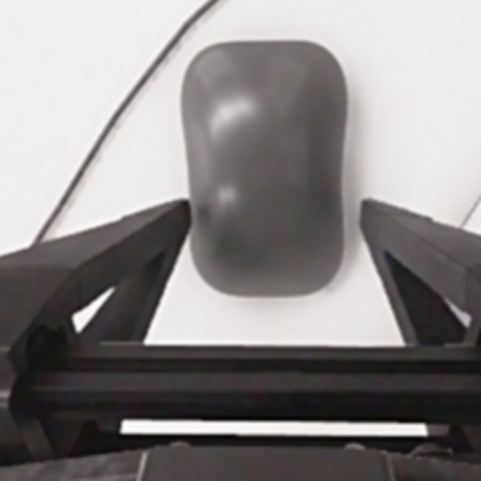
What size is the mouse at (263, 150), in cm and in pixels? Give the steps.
True size ≈ 10.0 cm
Edge pixels: (263, 40), (263, 297)
Size in the image = 297 − 40 = 257 px
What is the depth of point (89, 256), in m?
0.101
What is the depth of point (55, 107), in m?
0.193
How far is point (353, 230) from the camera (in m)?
0.200
